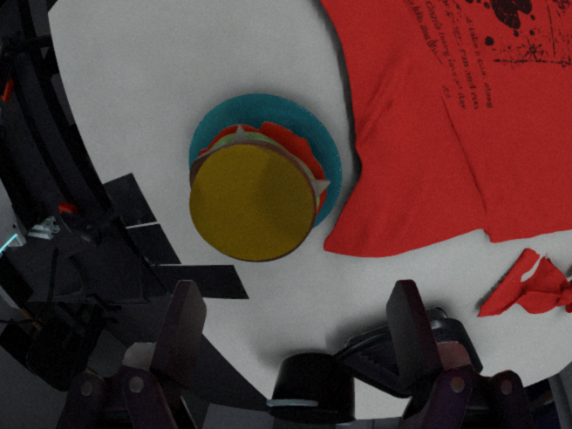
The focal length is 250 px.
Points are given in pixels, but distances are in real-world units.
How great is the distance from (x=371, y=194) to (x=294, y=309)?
152 millimetres

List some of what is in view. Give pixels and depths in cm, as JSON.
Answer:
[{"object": "mustard-yellow disc", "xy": [233, 184], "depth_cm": 11.4}, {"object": "tomato slice", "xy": [279, 132], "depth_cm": 12.7}, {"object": "black pot", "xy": [306, 382], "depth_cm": 25.1}]

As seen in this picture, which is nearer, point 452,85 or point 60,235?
point 452,85

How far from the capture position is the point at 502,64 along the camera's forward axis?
0.297 ft

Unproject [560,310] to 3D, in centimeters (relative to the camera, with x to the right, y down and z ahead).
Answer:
(40.9, 13.9, 19.4)

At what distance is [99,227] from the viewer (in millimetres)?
227

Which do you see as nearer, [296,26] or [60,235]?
[296,26]

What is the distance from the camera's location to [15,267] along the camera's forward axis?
49.5 centimetres

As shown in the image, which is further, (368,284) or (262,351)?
(262,351)

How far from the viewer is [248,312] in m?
0.263

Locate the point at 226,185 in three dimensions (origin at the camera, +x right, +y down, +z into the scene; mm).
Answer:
(-28, -14, 114)

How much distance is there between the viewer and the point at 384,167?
14.0 centimetres

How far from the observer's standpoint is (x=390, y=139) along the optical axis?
0.129 meters

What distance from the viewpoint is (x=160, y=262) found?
0.241 metres

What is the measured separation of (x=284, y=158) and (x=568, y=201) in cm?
24.3

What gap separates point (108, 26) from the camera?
116 mm

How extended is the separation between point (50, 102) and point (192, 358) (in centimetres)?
33.0

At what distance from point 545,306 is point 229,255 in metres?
0.332
